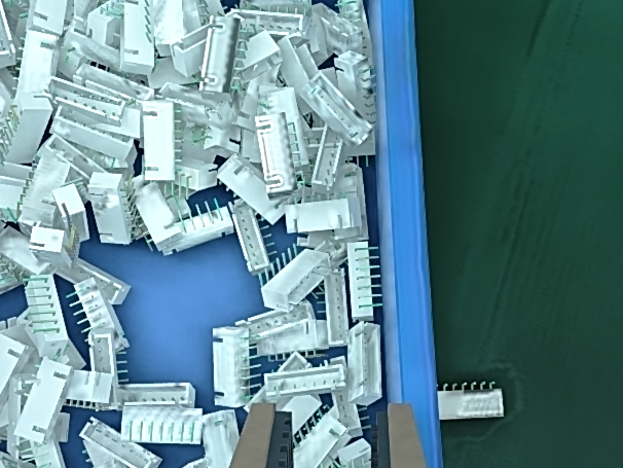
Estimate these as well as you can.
The distance between the lens and the white connector at column 280, row 184 is 0.216 m.
The segment joining the point at column 49, row 166 and the white connector at column 280, row 184 has a length of 0.060 m.
Measured from the camera, the point at column 49, row 166 is 0.231 m away.
From where the picture was taken, the point at column 565, row 415 is about 0.242 m away.
